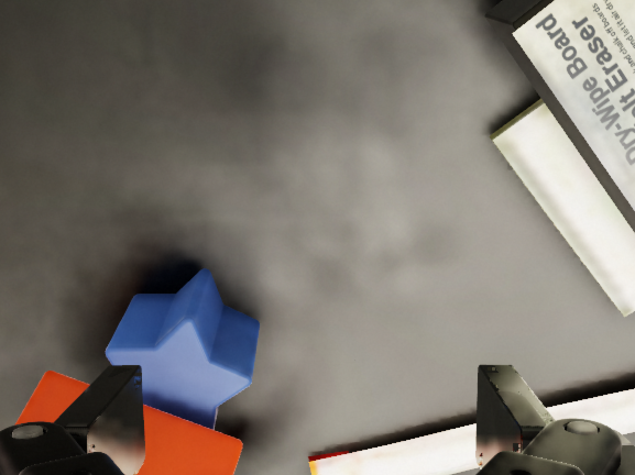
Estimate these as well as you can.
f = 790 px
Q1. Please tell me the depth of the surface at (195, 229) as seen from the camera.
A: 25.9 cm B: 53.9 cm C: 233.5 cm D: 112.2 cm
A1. A

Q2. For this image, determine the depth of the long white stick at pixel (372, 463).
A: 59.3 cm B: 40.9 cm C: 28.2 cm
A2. C

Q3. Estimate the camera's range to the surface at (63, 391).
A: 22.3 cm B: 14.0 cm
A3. A

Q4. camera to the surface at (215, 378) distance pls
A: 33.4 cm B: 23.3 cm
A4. B

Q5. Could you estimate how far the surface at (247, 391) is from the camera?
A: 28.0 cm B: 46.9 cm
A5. A

